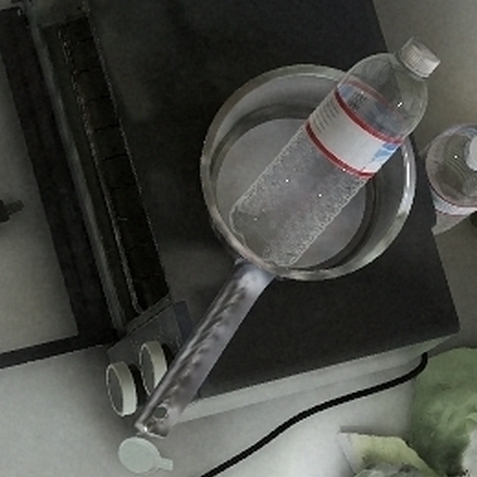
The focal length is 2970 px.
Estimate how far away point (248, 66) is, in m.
2.187
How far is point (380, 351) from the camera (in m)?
2.164
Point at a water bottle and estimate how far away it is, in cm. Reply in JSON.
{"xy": [325, 153], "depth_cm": 206.4}
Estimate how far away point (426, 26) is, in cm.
241.3
